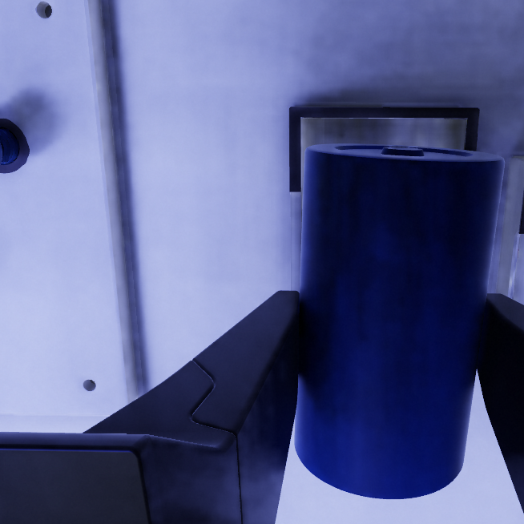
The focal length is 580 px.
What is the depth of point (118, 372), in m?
0.151
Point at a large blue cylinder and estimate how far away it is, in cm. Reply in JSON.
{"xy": [390, 441], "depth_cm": 9.5}
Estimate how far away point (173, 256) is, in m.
0.150
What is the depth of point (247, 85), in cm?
13.7
